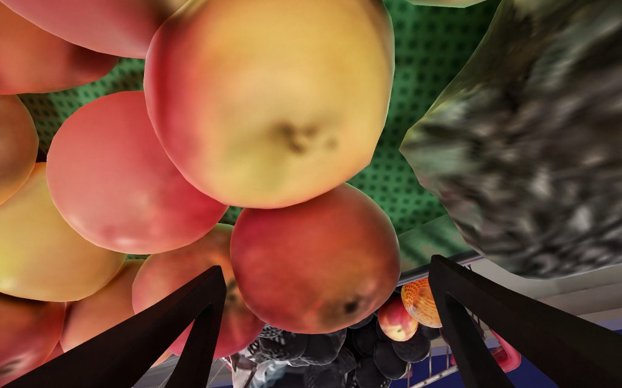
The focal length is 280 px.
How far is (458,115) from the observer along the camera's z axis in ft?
0.248

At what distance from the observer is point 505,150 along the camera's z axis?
6.9cm

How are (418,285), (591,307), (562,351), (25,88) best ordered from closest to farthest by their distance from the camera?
(562,351) → (25,88) → (418,285) → (591,307)

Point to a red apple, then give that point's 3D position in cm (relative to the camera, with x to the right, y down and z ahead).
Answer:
(330,273), at (0.7, 2.7, 9.5)

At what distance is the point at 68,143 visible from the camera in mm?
100

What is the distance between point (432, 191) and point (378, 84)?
0.040 meters

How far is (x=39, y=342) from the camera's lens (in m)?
0.148

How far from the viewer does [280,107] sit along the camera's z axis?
0.215ft

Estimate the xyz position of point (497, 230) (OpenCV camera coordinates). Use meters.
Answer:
(0.050, 0.010, 0.075)

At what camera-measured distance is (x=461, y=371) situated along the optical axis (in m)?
0.093

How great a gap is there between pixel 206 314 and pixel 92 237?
57 mm

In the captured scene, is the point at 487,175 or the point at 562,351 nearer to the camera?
the point at 562,351

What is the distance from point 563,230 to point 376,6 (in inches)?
2.87

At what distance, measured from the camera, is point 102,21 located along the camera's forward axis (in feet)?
0.227

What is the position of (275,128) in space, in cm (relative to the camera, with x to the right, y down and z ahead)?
(-0.9, -1.6, 6.9)

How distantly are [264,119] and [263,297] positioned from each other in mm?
65

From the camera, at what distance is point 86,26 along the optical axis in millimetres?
70

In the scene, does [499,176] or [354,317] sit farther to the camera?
[354,317]
